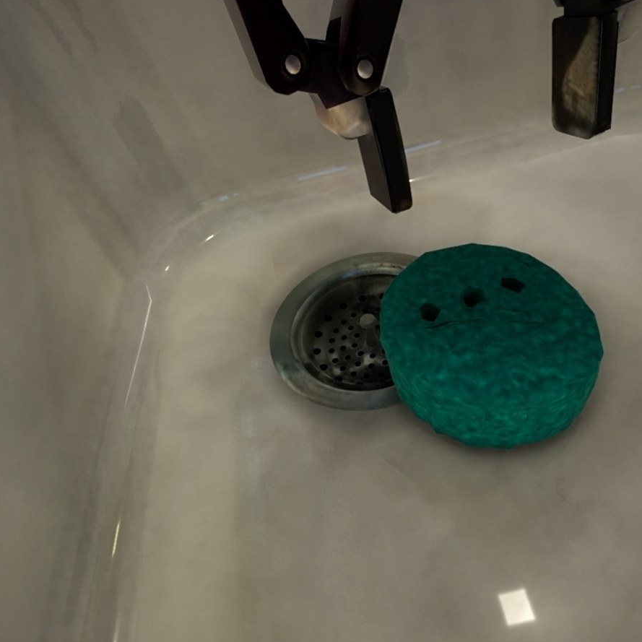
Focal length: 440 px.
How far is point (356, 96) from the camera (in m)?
0.13
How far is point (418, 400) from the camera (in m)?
0.19
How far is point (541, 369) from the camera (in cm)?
17.1
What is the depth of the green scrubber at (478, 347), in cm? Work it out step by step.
True size ~ 8.8 cm
Edges: (390, 370), (595, 318)
Size in pixels = sqrt((595 - 390)**2 + (370 - 318)**2) = 211 px
Depth = focal length * true size / size in pixels = 440 * 8.8 / 211 = 18.4 cm
